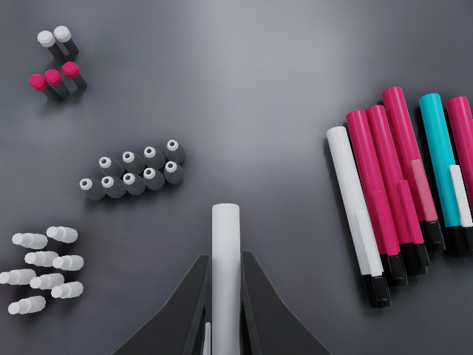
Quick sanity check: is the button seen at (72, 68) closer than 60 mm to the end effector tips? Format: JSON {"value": false}
